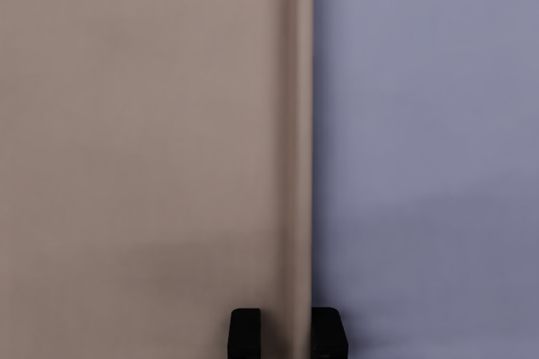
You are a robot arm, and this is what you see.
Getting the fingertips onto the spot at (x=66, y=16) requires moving 6 cm left, 9 cm up and 3 cm forward.
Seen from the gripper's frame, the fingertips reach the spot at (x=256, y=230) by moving 1 cm left, 3 cm up and 1 cm forward.
